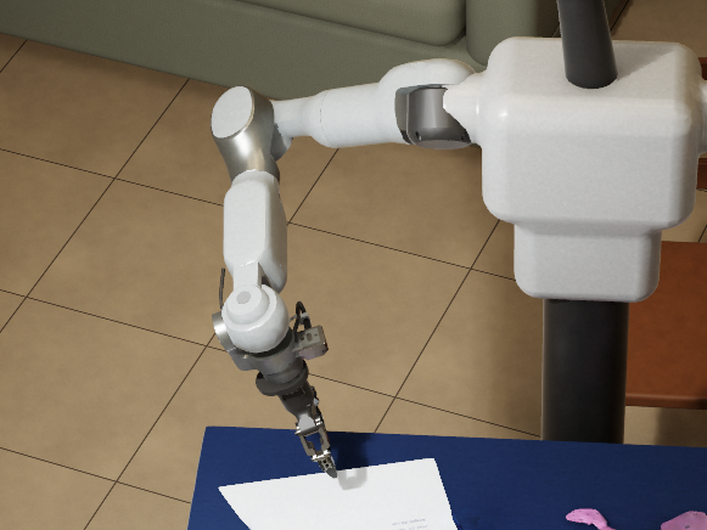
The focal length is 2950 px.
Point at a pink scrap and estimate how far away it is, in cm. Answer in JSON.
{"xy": [590, 518], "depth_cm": 435.8}
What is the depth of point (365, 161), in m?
6.210
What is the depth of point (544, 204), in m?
4.208
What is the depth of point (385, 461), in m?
4.470
